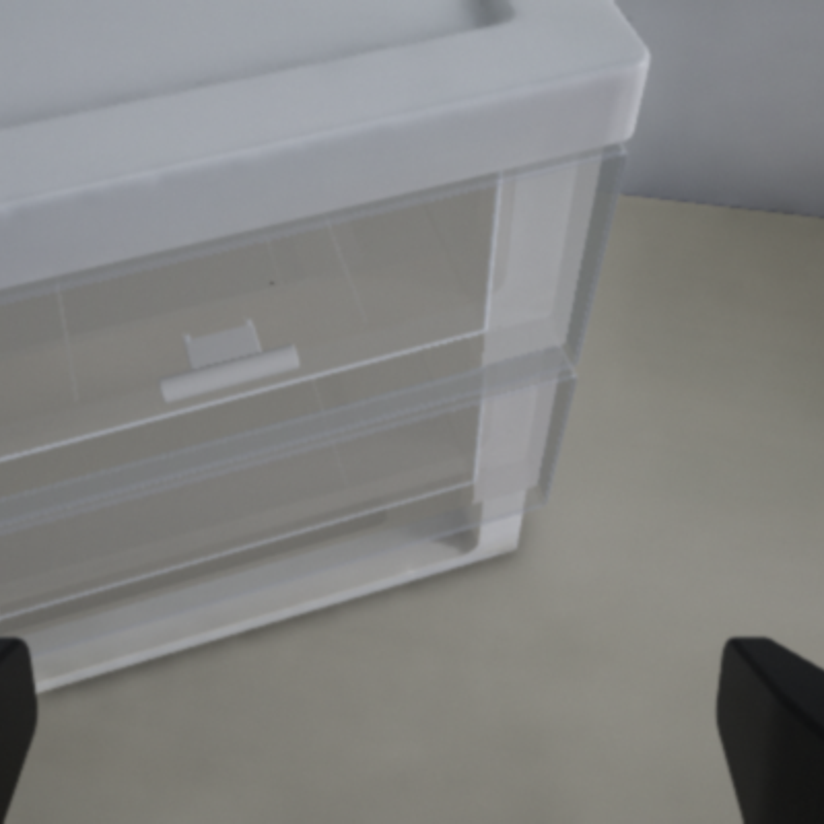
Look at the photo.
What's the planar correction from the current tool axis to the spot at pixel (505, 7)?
right: 2.1 centimetres; up: 7.1 centimetres
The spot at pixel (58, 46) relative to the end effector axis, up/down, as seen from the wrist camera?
up: 6.4 centimetres
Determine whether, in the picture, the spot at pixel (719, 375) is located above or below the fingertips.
above
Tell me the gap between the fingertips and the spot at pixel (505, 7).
13.3 centimetres
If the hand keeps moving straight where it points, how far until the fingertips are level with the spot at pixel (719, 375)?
32.0 centimetres
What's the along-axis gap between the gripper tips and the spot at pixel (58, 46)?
10.7 centimetres
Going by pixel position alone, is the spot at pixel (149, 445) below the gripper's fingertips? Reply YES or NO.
NO
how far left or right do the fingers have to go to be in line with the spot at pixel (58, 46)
left: 6.2 centimetres
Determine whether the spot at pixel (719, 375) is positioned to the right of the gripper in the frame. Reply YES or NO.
YES
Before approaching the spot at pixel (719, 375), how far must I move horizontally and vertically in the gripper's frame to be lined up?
right: 13.6 centimetres; down: 6.4 centimetres
